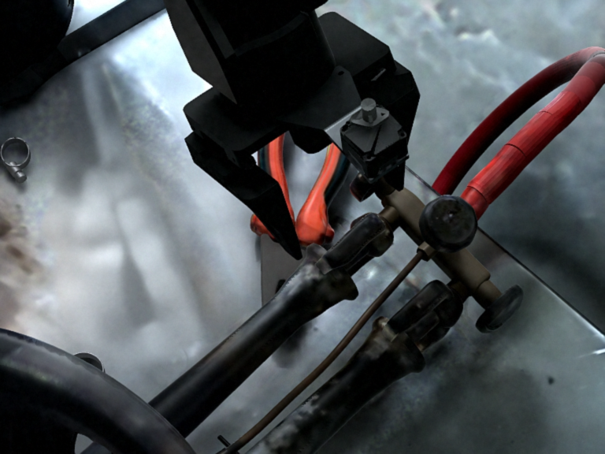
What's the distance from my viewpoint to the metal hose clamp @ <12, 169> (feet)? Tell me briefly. Looks like 4.8 feet.
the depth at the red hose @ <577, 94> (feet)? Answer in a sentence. The red hose @ <577, 94> sits about 4.8 feet away.
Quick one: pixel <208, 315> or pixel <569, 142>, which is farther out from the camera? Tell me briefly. Farther: pixel <569, 142>
